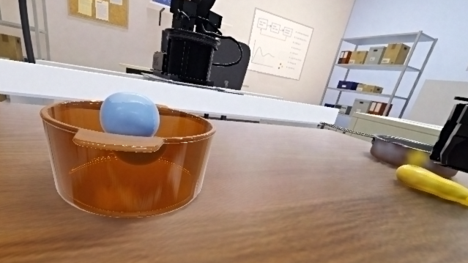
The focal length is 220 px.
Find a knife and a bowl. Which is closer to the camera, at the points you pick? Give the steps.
Knife: at (436, 185), depth ≈ 18.8 cm
Bowl: at (163, 171), depth ≈ 9.3 cm
Comparison: 9.3 < 18.8
Closer: bowl
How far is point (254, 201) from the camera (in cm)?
13.3
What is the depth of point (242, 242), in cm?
9.8
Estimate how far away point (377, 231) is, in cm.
12.5
